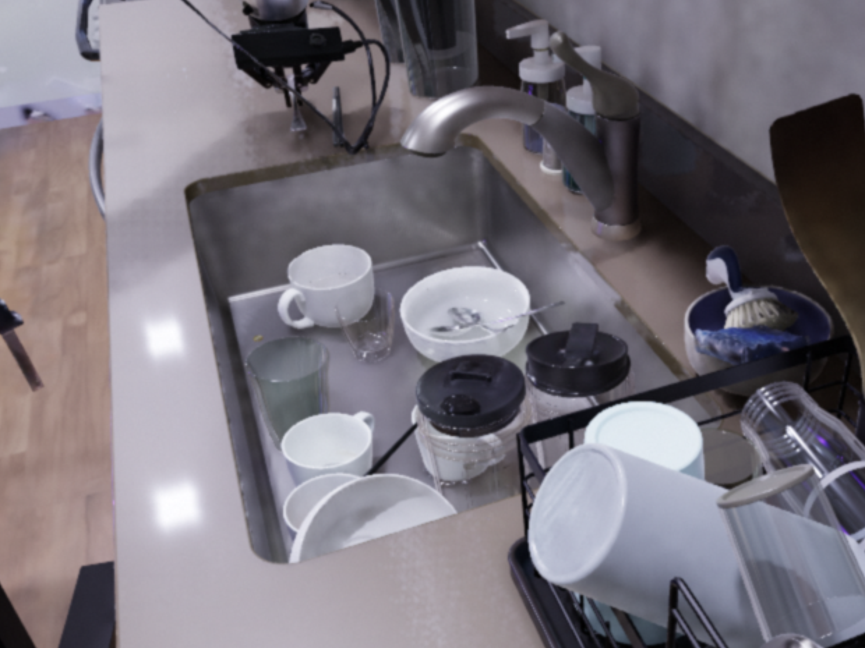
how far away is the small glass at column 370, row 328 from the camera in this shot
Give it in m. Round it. 1.14 metres
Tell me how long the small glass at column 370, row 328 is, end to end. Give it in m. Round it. 0.09 metres
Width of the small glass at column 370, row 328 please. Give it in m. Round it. 0.07 metres
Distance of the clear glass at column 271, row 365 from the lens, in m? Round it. 1.03 metres
